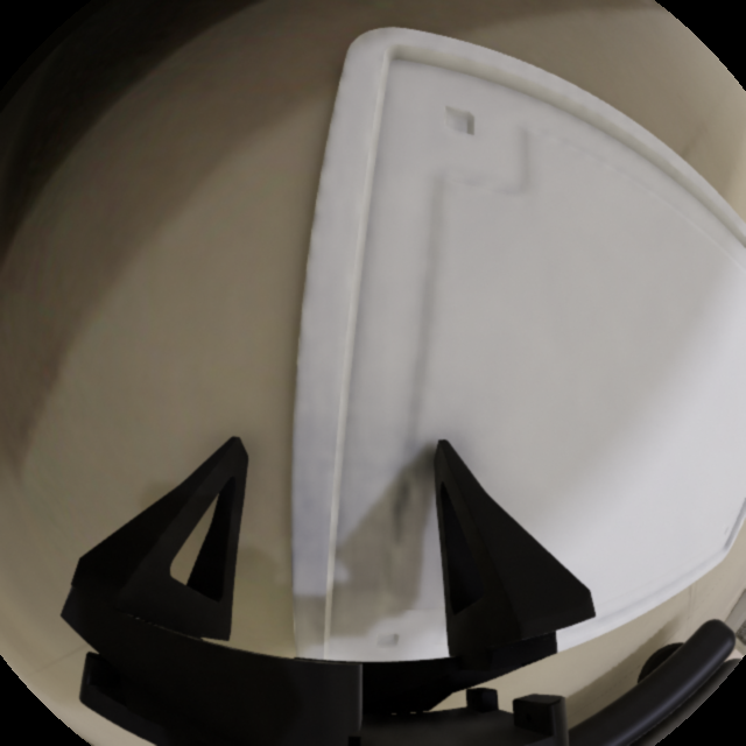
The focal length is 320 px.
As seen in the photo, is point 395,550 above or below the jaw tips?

below

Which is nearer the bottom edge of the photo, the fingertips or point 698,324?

the fingertips

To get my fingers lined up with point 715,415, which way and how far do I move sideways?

0.270 meters to the right

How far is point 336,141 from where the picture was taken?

0.094 meters

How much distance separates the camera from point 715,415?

0.141 meters

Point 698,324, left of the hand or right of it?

right

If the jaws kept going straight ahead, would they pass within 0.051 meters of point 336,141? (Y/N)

N

